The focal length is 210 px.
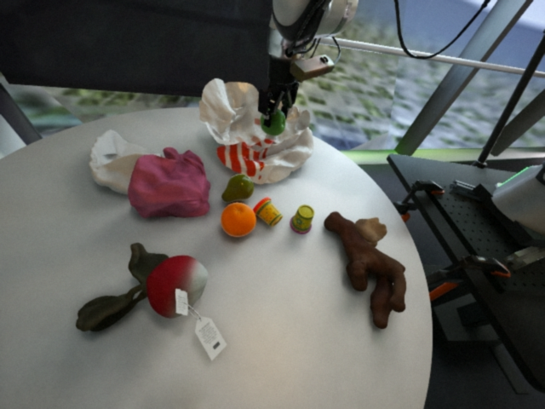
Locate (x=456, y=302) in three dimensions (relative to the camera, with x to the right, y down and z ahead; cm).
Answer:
(101.3, 54.3, 115.1)

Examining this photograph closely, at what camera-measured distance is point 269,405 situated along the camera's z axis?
0.286m

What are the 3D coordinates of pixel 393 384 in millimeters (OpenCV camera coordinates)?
(188, 279, 323)

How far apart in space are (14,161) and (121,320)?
497mm

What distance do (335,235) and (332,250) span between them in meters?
0.046

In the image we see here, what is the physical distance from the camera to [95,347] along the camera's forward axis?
11.67 inches

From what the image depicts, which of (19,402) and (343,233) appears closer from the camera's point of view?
(19,402)

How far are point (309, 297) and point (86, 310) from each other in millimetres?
350

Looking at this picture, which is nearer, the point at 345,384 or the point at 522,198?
the point at 345,384

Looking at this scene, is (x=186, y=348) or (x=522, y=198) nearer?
(x=186, y=348)

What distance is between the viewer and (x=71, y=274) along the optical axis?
352 millimetres

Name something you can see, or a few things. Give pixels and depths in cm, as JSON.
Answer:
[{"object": "orange fruit", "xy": [237, 216], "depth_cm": 40.6}, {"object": "green apple", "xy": [278, 129], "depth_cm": 61.9}, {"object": "brown toy", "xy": [364, 256], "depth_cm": 40.1}, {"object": "plush radish", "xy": [160, 280], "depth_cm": 27.8}]

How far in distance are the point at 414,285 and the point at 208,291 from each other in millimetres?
422

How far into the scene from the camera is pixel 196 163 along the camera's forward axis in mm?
531

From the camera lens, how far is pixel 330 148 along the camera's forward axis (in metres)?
0.754

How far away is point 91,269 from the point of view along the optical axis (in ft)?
1.189

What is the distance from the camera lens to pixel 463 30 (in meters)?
0.365

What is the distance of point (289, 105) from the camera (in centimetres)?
61.0
